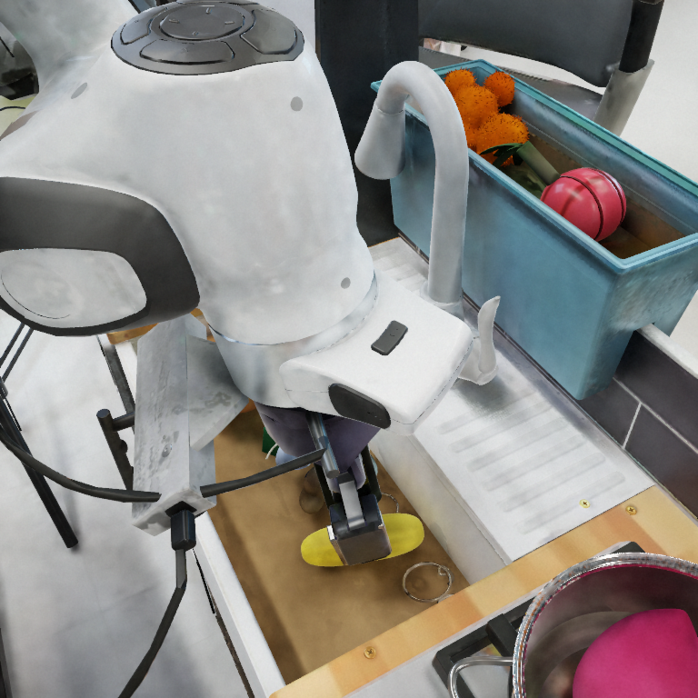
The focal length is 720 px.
the key ring at (447, 570) measured width = 3.4 centimeters
Euclidean the toy at (595, 201)–the key ring at (447, 570) = 28.0 centimeters
estimated depth of the grey faucet spout at (452, 174) = 42.5 centimeters
depth at the toy at (595, 201) = 42.7 centimeters
